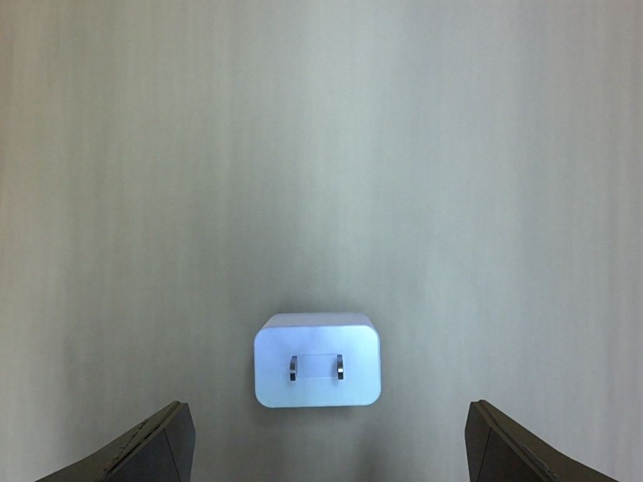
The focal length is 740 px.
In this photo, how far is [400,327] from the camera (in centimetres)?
25.8

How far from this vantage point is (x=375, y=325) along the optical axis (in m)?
0.258

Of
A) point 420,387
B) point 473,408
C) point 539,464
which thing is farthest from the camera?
point 420,387

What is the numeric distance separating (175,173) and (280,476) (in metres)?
0.112

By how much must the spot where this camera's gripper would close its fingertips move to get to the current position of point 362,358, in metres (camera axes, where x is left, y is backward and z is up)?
(-0.011, -0.068, -0.004)

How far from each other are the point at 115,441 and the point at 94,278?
152mm

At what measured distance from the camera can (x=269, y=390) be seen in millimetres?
210

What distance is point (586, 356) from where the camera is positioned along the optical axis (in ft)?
0.845

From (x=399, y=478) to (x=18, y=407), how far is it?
0.135m

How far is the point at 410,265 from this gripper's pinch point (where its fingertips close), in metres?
0.122

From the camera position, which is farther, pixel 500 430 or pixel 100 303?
pixel 100 303

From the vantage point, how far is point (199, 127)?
0.854 ft

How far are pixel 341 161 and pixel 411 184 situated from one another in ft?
0.084

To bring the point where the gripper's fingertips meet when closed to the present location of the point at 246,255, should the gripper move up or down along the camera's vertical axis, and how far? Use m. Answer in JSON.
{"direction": "up", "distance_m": 0.024}

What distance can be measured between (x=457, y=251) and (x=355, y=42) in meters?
0.081

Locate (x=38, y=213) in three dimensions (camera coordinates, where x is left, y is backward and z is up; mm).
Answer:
(99, -260, 10)

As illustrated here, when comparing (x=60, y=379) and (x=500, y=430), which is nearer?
(x=500, y=430)

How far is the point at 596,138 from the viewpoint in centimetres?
25.9

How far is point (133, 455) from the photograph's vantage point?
11.0cm

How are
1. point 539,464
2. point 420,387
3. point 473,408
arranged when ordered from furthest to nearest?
point 420,387 > point 473,408 > point 539,464

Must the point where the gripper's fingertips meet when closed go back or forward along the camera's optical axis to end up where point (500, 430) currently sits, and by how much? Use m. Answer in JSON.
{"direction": "back", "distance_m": 0.021}

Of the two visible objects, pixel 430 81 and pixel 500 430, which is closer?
pixel 500 430

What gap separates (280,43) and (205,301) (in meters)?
0.094

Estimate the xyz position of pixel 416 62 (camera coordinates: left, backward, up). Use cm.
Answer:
(-3.3, -26.0, 6.3)

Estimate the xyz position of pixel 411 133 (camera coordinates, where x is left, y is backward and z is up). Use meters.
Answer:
(-0.032, -0.259, 0.037)

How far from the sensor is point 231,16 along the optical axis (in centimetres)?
26.1

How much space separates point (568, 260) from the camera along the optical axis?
25.8 centimetres
